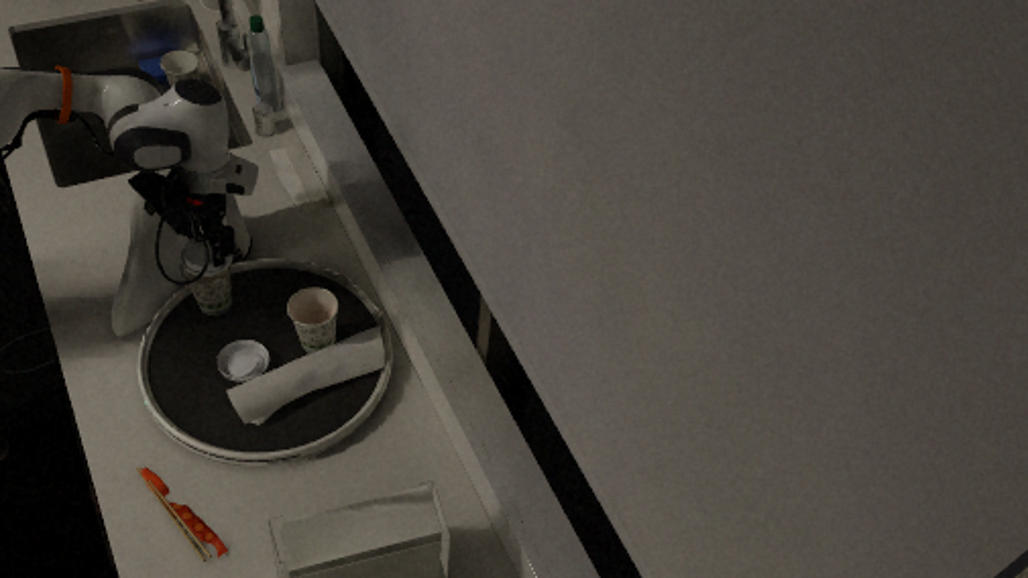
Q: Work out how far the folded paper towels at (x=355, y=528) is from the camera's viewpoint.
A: About 1.48 m
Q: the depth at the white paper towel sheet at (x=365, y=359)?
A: About 1.82 m
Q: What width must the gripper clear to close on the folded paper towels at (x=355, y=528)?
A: About 0.09 m
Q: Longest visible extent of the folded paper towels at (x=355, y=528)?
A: About 0.23 m
